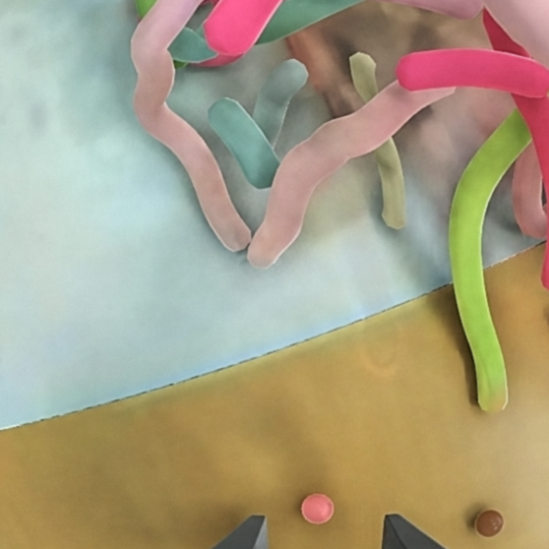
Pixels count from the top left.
The spot at pixel (38, 142) or the spot at pixel (17, 25) — which is the hand nearer to?
=> spot at pixel (38, 142)
